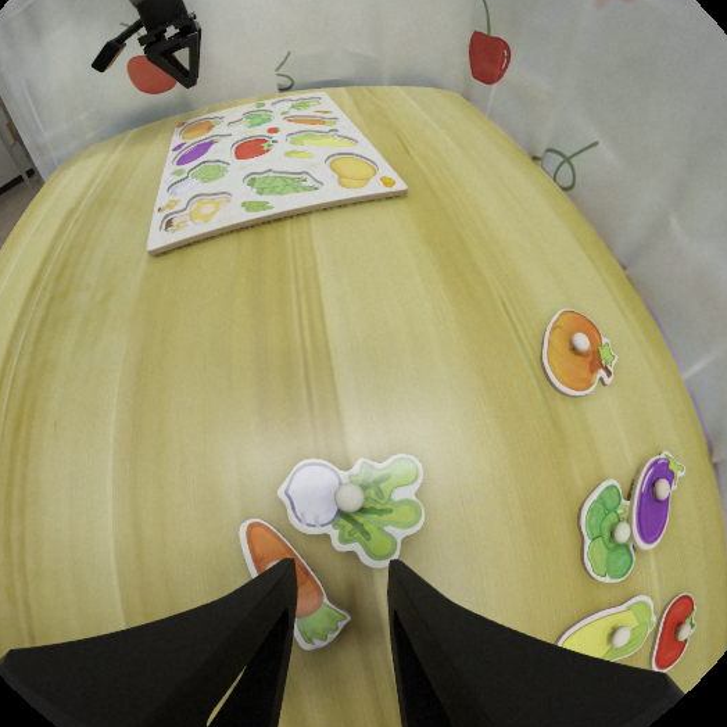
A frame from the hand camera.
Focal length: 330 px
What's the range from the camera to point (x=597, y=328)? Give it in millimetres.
202

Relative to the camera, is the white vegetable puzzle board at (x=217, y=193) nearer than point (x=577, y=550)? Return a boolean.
False

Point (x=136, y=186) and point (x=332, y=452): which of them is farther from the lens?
point (x=136, y=186)

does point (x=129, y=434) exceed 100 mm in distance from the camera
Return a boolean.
True

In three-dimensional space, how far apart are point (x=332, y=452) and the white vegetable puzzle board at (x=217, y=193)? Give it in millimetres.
243

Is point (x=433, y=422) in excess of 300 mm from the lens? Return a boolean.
False

